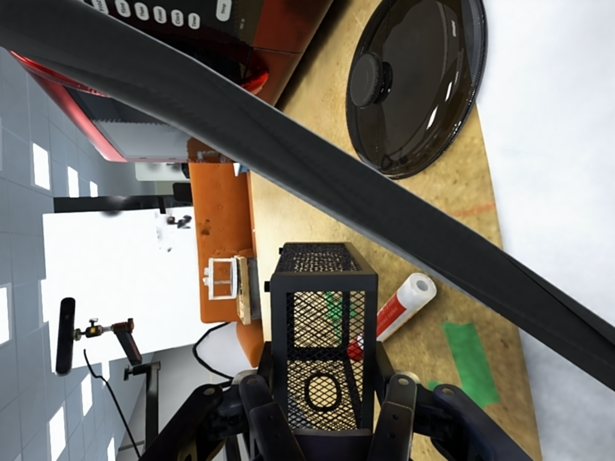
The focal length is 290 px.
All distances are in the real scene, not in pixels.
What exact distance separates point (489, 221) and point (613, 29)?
0.267 ft

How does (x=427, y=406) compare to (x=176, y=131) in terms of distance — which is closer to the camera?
(x=427, y=406)

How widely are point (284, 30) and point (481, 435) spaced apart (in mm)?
310

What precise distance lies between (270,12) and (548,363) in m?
0.295

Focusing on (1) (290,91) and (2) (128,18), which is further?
(1) (290,91)

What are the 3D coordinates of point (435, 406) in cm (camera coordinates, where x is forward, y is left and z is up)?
(13.1, -5.8, -7.9)

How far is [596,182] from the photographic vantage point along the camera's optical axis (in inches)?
4.22

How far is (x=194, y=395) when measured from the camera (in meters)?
0.130

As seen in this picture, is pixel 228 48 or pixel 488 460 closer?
pixel 488 460

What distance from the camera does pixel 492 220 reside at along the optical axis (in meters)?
0.146

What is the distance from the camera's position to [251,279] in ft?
6.349

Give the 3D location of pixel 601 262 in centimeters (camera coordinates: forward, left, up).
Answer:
(10.7, -10.8, -1.2)

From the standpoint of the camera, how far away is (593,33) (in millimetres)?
105

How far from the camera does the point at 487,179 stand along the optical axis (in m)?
0.147

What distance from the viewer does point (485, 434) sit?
0.110 metres

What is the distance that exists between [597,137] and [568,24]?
0.150ft

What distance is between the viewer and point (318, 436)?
110 millimetres

